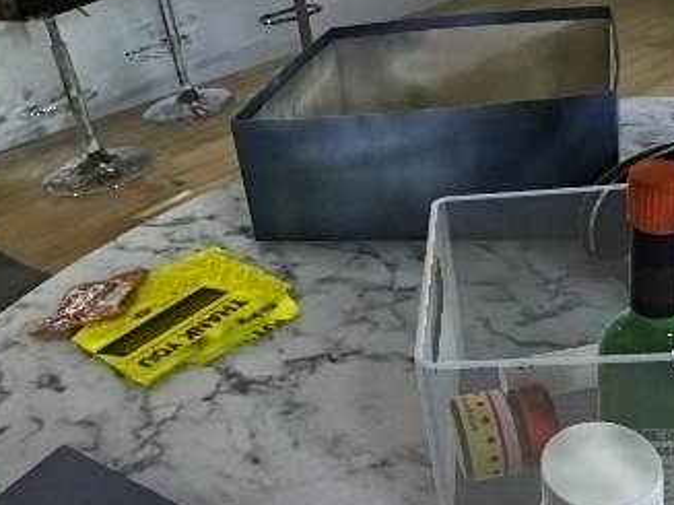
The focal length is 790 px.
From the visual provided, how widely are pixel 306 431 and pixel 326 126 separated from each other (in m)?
0.248

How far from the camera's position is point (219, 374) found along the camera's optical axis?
1.797ft

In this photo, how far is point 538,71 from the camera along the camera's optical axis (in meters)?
0.825

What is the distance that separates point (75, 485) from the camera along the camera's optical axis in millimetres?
433

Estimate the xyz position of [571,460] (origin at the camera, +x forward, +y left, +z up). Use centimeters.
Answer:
(30.2, -9.1, -8.0)

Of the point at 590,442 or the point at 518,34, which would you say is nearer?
the point at 590,442

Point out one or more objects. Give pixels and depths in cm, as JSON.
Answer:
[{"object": "small reddish-brown packet", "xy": [114, 289], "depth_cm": 65.5}, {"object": "yellow flat package", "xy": [211, 312], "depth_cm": 61.0}, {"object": "dark blue box", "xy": [339, 178], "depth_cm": 64.3}]

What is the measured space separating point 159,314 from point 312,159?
0.172 metres

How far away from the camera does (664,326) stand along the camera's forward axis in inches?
12.87

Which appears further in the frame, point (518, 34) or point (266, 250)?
point (518, 34)

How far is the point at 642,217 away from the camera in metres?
0.306

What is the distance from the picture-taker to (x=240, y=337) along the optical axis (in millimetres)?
578

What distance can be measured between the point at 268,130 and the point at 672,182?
0.398 metres

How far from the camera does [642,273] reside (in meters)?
0.320

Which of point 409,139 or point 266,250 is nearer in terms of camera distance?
point 409,139

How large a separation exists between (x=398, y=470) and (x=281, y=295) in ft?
0.688

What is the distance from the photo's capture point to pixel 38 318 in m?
0.653

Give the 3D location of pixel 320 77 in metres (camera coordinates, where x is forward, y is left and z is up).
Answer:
(0.840, 0.017, 0.189)
